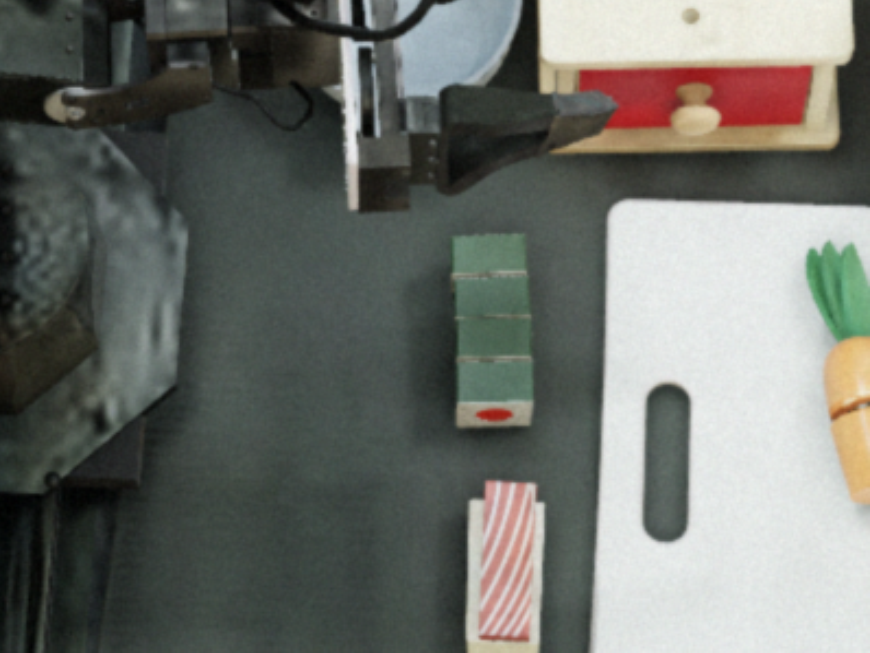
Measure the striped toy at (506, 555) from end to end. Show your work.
Real span ≈ 7.7 cm
Edge pixels: (503, 639), (510, 483)
Span in the image = sqrt((510 - 503)^2 + (639 - 483)^2) = 156 px
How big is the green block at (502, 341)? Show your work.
Real span ≈ 3.7 cm
Edge pixels: (454, 341), (531, 341)
Span in the image = 531 - 454 = 77 px
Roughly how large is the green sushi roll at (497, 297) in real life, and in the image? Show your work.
Real span ≈ 3.6 cm
Edge pixels: (454, 297), (528, 297)
Span in the image = 528 - 454 = 74 px
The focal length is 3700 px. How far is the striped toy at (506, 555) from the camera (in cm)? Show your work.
Depth = focal length * real span / span in the image = 3700 * 7.7 / 156 = 182.6 cm
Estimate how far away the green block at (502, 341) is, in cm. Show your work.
Depth = focal length * real span / span in the image = 3700 * 3.7 / 77 = 177.8 cm
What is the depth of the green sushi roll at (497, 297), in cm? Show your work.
Depth = focal length * real span / span in the image = 3700 * 3.6 / 74 = 180.0 cm
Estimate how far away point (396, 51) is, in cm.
156.5
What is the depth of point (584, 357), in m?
1.826
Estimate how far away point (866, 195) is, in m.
1.851
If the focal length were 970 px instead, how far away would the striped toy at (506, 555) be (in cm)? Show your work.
Depth = focal length * real span / span in the image = 970 * 7.7 / 156 = 47.9 cm
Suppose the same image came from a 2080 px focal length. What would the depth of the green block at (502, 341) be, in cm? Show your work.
Depth = focal length * real span / span in the image = 2080 * 3.7 / 77 = 99.9 cm
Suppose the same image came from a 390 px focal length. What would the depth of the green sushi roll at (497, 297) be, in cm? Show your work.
Depth = focal length * real span / span in the image = 390 * 3.6 / 74 = 19.0 cm
